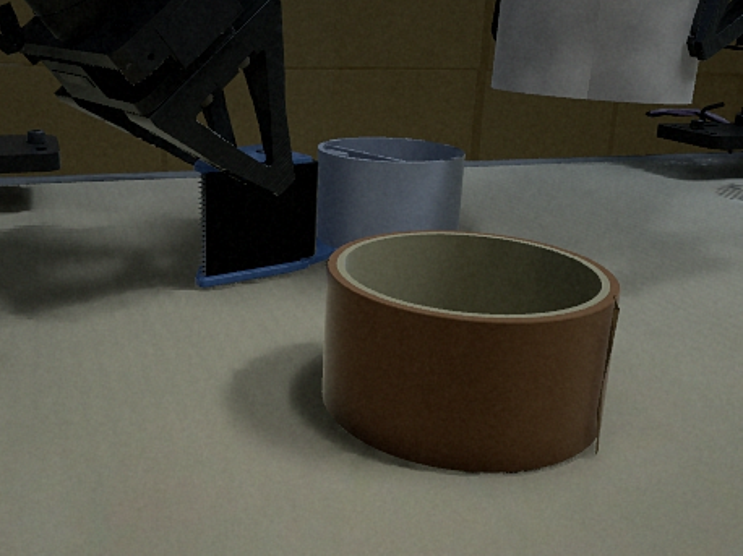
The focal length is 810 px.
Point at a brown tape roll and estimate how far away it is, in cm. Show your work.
Position in the image: (432, 334)
Edge pixels: (324, 340), (609, 362)
Size in pixels = sqrt((609 - 324)**2 + (362 - 340)**2) = 286 px
True size ~ 7.9 cm
Distance from the camera = focal length * true size / size in pixels = 810 * 7.9 / 286 = 22.4 cm
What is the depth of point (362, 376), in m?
0.224
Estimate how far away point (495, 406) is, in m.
0.210
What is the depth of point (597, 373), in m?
0.223
